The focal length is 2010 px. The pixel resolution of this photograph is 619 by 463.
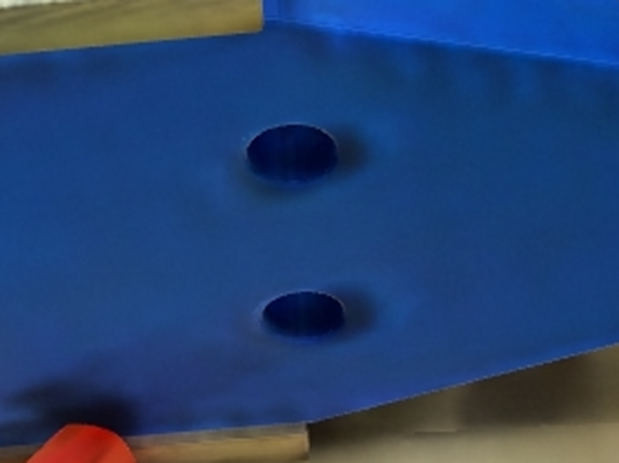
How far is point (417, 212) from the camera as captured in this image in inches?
12.09

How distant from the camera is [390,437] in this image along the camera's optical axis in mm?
360

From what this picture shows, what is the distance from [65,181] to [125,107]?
0.02m

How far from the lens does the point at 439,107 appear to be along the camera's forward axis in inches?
11.36

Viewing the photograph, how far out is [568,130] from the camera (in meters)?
0.29

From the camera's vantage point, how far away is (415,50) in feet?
0.91

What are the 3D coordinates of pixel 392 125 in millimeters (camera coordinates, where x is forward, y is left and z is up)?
(291, -12, 15)

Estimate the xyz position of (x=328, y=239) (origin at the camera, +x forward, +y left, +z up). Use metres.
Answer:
(0.311, -0.003, -0.001)

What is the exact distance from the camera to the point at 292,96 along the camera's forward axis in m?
0.28

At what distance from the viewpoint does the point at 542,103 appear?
0.29m

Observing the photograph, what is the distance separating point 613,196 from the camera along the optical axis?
0.31 meters

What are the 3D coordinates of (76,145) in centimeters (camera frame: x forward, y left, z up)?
(28.9, 3.4, 1.2)

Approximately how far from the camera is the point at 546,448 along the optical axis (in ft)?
1.17
